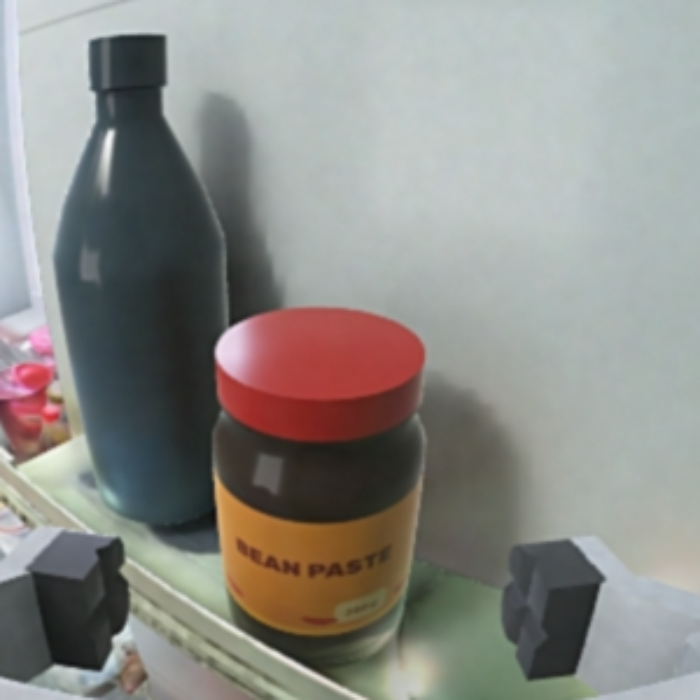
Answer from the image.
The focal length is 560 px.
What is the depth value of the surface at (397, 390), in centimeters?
13.5 cm
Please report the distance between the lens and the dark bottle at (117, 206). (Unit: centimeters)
17.6 cm
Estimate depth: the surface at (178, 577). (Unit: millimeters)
211 mm
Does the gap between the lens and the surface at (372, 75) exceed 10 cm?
yes
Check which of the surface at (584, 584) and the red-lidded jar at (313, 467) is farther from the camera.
the red-lidded jar at (313, 467)
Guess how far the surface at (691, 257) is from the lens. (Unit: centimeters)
14.4 cm
